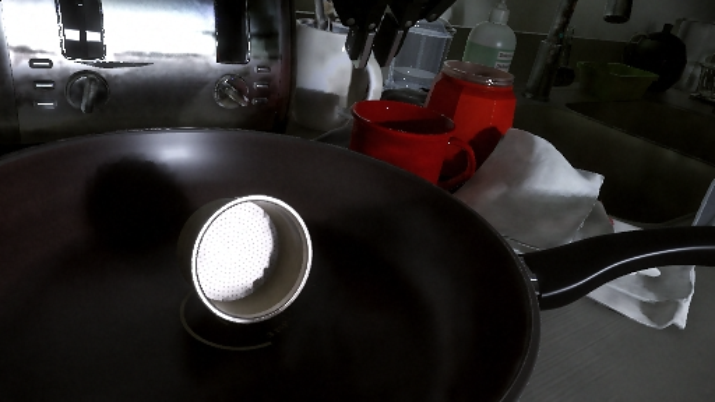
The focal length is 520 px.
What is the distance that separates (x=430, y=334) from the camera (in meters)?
0.308

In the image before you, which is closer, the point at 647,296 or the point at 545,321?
the point at 545,321

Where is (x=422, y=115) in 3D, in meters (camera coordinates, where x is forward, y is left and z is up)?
(0.469, -0.059, 0.078)

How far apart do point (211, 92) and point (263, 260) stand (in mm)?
224

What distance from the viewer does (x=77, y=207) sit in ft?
1.118

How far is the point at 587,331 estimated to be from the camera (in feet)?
1.120

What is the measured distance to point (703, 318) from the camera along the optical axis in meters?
0.379

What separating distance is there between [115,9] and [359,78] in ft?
0.865

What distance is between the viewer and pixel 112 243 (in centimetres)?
33.7

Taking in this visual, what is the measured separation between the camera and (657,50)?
1274 millimetres

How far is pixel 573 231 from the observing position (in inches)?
14.18

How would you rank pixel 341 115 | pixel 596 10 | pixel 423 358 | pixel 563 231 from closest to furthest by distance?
pixel 423 358
pixel 563 231
pixel 341 115
pixel 596 10

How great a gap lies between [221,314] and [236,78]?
0.895 ft

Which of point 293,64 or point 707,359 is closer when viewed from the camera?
point 707,359

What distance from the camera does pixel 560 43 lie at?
0.942m

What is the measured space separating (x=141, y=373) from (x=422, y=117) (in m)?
0.317

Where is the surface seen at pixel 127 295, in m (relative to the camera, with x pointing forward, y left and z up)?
(0.294, 0.131, -0.054)

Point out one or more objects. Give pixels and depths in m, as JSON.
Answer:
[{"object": "black teapot", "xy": [665, 60], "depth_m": 1.268}, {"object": "faucet", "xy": [550, 59], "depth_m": 0.946}, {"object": "green tub", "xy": [606, 78], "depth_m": 1.070}]
